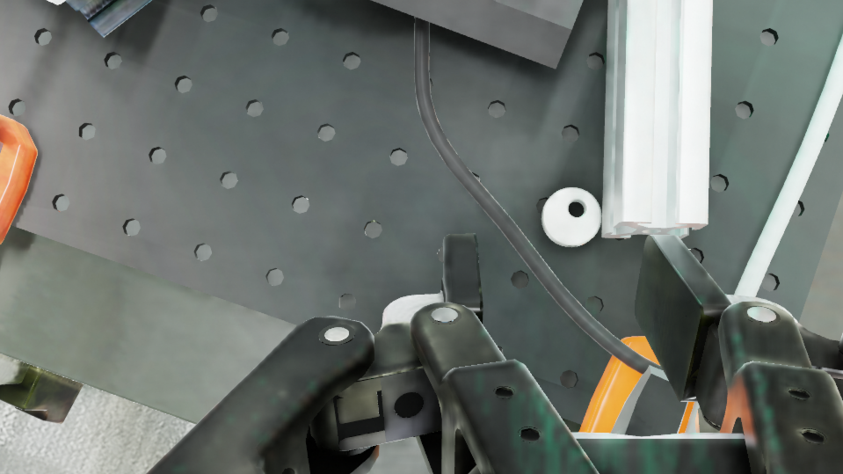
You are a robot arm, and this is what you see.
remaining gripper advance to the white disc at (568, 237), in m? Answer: Approx. 0.055m.
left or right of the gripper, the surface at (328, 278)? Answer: Left.
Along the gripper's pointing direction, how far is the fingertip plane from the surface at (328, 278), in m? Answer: Approx. 0.053m.
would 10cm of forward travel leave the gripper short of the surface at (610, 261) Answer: No.
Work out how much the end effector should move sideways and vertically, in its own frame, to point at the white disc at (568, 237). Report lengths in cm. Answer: Right: 1.4cm and down: 1.5cm.
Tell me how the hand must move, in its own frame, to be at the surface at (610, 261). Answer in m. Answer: Right: 0.029m, down: 0.023m and forward: 0.054m.
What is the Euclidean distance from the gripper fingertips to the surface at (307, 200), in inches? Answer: Approx. 3.9in.
